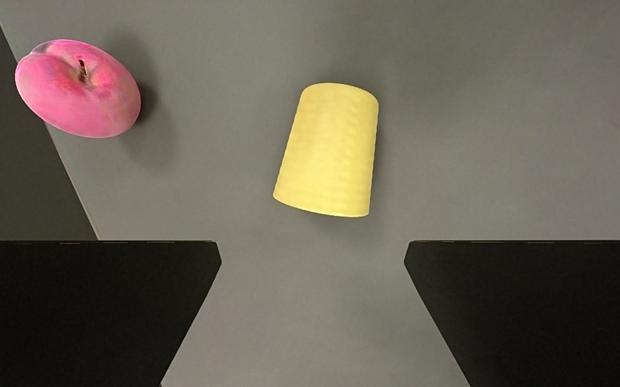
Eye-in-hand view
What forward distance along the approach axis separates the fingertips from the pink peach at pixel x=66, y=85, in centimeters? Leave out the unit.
11.9

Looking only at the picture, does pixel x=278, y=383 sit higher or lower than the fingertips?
lower

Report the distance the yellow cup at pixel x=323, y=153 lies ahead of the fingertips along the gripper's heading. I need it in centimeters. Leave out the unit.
6.7

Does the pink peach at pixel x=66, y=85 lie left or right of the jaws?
left

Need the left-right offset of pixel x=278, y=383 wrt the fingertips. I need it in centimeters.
4.4 to the left

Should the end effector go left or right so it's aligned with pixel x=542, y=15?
right

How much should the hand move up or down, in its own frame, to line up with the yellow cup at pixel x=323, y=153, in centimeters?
1.6 up

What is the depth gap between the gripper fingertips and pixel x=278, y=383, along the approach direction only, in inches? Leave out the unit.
2.4

